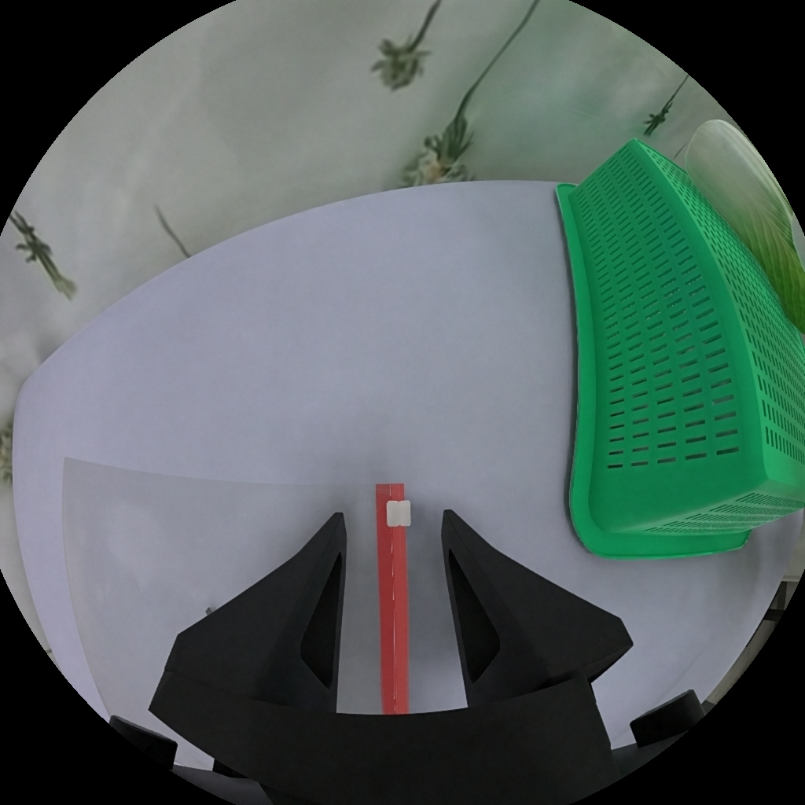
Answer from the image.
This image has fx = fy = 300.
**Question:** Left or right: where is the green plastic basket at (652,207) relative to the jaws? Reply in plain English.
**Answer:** The side of the gripper that the green plastic basket is on is the right.

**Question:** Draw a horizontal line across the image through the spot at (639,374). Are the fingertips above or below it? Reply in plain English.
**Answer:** The fingertips appear below the spot at (639,374) in the image.

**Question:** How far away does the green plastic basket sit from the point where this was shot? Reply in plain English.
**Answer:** Judging by eye, the green plastic basket is 11.7 cm from the camera.

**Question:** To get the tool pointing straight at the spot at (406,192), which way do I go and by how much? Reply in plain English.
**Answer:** Pointing the fingers straight at the spot at (406,192) calls for a shift of 1.5 cm right and 16.5 cm up.

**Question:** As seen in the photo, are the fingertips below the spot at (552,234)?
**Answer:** Yes.

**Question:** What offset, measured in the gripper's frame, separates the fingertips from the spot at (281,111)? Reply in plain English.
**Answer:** The arm brings its fingertips to the spot at (281,111) by translating the gripper 7.0 cm left, 21.3 cm up and 10.2 cm forward.

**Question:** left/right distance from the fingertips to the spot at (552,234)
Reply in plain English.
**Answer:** Laterally, the spot at (552,234) lies away from the gripper tips by 13.5 cm right.

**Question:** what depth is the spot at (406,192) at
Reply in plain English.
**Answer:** Measured from the camera, the spot at (406,192) is 20.5 cm away.

